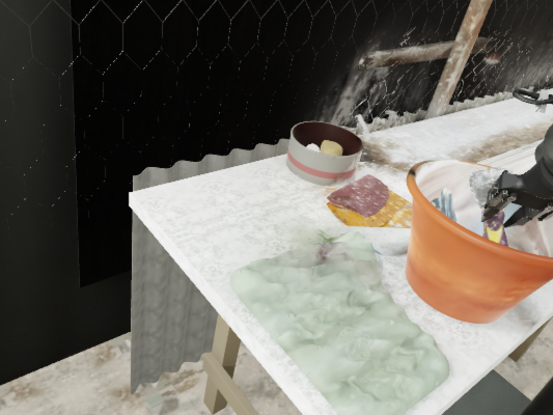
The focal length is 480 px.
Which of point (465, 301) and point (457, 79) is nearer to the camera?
point (465, 301)

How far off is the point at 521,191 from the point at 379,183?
0.475 metres

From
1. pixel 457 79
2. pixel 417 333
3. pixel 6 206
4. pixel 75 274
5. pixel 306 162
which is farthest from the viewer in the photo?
pixel 457 79

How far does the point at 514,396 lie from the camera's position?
57.50 inches

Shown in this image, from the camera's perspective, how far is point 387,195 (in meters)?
1.091

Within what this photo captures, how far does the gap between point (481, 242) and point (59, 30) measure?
93.1cm

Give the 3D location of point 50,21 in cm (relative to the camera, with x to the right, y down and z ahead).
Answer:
(-47.7, -39.3, 99.3)

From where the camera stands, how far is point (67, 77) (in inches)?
42.69

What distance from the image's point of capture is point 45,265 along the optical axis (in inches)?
52.33

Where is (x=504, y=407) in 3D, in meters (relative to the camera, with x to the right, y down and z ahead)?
(0.668, 0.585, 1.423)

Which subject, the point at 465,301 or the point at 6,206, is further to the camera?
the point at 6,206

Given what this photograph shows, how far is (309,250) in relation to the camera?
87.0cm

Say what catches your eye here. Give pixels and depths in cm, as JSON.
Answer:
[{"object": "pale green cloth", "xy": [363, 347], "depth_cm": 70.0}, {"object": "orange sheet", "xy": [389, 217], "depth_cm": 102.4}, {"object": "wooden pole", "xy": [451, 68], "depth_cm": 150.0}, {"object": "maroon sheet", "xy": [358, 200], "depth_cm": 105.0}, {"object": "round grey container", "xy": [312, 131], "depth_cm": 118.2}]

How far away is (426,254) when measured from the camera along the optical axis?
0.772 m

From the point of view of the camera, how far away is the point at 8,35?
963mm

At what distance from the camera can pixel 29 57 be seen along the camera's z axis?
3.302ft

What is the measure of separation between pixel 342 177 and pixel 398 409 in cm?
56.3

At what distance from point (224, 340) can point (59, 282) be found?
536mm
